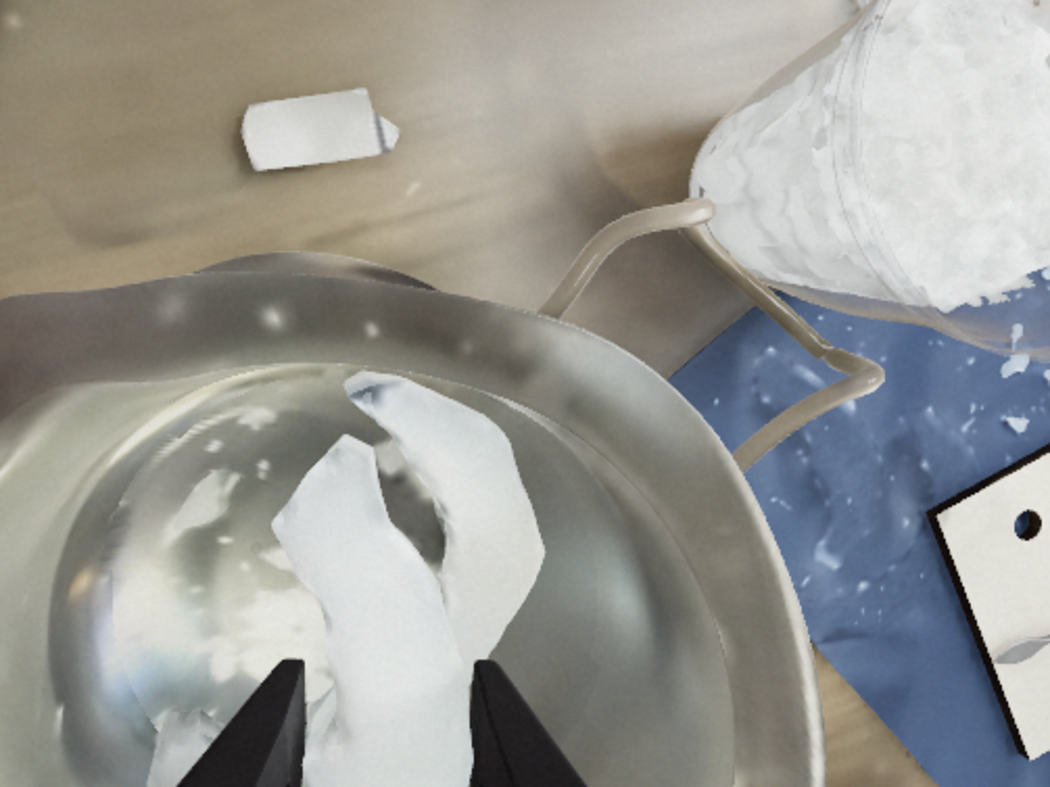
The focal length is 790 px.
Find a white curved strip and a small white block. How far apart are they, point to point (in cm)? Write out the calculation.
White curved strip: pixel (412, 717), depth ~ 9.9 cm
Small white block: pixel (305, 142), depth ~ 22.7 cm
Gap across the image ~ 11.3 cm
Depth gap = 22.7 - 9.9 = 12.8 cm
Distance = sqrt(gap across the image**2 + depth gap**2) = sqrt(11.3**2 + 12.8**2) = 17.1 cm
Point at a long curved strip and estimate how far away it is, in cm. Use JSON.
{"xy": [474, 525], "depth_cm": 13.9}
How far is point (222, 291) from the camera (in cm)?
8.9
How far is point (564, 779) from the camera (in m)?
0.075
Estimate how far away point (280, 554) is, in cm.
15.5
